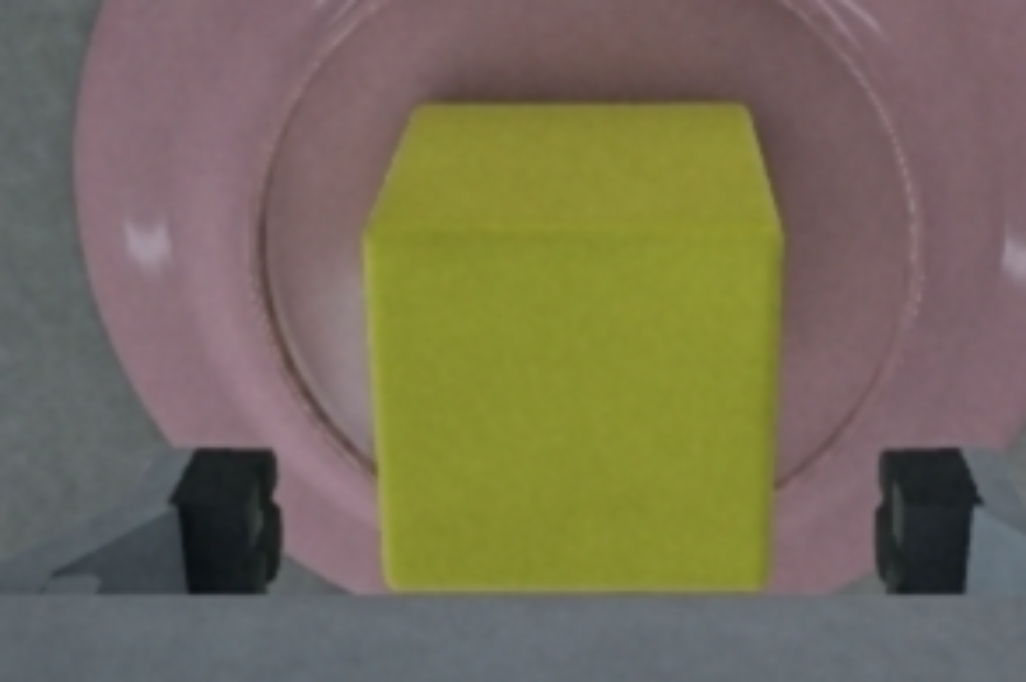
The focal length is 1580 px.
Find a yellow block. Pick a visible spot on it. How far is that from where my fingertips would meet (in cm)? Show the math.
Where the fingertips would meet: at (578, 490), depth: about 20.9 cm
Yellow block: at (548, 358), depth: about 22.6 cm
Forward = object depth - fingertip depth = 22.6 - 20.9 = 1.7 cm
Right of the fingertips: about -0.5 cm
Down from the fingertips: about -1.6 cm
Straight-line distance = sqrt(forward^2 + right^2 + down^2) = sqrt(1.7^2 + (-0.5)^2 + (-1.6)^2) = 2.4 cm
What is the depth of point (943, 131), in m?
0.284
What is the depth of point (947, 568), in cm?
19.1
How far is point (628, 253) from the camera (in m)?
0.220
